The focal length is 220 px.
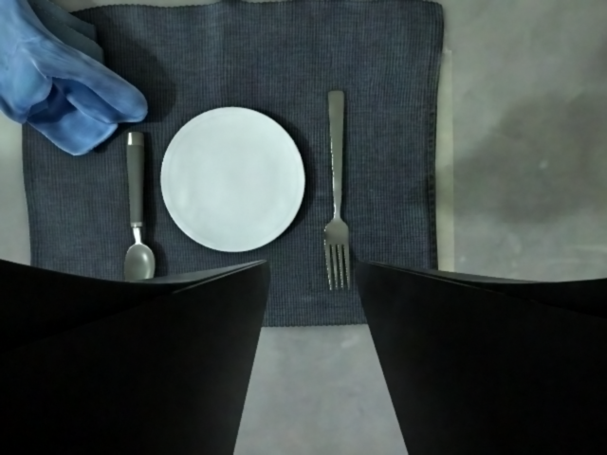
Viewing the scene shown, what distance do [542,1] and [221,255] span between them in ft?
1.377

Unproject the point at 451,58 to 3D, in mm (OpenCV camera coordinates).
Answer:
(153, -174, 222)

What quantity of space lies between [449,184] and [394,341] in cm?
22.1

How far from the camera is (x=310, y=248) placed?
226 millimetres

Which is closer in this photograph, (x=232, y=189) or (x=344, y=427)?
(x=232, y=189)

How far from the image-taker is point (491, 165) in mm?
226

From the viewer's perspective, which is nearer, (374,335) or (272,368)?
(374,335)

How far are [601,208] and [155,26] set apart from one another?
49.9 centimetres

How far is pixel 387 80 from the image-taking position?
0.720ft

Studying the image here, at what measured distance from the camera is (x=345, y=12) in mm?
217

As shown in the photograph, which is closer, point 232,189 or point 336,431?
point 232,189

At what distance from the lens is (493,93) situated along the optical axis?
223 millimetres

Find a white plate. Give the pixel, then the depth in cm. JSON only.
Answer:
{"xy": [217, 200], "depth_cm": 21.5}

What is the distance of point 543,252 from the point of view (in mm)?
229

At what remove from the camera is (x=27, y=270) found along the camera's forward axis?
15 millimetres

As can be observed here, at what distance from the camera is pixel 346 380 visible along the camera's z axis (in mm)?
234

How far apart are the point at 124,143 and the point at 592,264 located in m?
0.507

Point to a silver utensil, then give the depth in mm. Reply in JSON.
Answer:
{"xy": [141, 269], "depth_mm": 225}

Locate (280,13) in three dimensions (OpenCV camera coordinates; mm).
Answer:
(-23, -216, 218)
